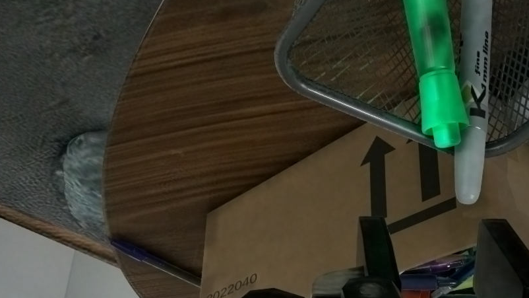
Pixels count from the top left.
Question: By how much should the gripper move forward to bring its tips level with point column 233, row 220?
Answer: 26.6 cm

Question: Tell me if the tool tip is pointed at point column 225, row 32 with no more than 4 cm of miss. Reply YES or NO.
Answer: NO

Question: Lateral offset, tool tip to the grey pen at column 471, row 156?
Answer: Right by 2.5 cm

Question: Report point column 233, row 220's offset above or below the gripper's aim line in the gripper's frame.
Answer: Down by 10.5 cm

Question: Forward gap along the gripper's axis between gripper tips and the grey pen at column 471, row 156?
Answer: 5.8 cm

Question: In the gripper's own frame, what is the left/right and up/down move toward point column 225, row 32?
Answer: Left by 7.6 cm, up by 3.5 cm

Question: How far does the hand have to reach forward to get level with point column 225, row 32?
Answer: 18.9 cm

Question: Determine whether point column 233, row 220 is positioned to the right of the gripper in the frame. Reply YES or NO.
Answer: NO

